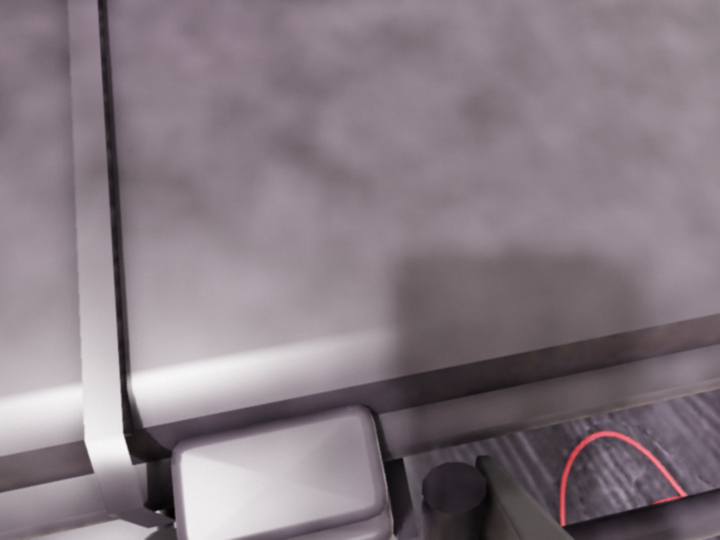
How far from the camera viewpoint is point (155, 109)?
7.5cm

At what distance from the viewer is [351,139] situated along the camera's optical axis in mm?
75

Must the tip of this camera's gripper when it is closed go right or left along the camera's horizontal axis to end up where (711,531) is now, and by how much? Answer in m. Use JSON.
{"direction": "right", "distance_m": 0.076}

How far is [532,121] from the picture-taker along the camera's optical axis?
7.7 centimetres

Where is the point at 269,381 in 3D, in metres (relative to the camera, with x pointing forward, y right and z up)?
(0.065, -0.011, -0.013)

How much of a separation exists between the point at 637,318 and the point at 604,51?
41 mm

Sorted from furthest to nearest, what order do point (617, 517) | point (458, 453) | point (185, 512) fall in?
point (458, 453)
point (617, 517)
point (185, 512)

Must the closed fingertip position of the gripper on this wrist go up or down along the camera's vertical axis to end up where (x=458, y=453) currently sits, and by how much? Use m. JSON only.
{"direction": "down", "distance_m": 0.082}

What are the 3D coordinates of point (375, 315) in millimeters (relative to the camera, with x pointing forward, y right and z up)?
(67, 2, -6)

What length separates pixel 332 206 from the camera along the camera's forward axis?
7.1cm

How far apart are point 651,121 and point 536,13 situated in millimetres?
24

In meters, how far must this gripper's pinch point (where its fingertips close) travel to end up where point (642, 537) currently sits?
0.062

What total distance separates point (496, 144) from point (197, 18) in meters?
0.047

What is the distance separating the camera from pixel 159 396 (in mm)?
64

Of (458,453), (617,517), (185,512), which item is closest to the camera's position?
(185,512)

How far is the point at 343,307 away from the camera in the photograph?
0.220ft

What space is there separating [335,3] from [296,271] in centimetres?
4.3

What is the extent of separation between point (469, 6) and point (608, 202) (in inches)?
1.45

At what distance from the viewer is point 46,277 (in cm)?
6.7

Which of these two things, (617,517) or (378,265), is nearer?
(378,265)

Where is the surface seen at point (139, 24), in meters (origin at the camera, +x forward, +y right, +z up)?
(0.079, -0.032, 0.035)

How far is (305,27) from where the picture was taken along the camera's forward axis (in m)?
0.080

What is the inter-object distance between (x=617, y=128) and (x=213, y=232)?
5.8 cm

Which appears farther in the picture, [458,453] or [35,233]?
[458,453]

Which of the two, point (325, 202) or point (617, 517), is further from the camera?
point (617, 517)

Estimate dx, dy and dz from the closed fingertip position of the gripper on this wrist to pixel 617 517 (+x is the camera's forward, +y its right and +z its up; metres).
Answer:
(0.012, 0.055, -0.013)

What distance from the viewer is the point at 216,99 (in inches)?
2.99
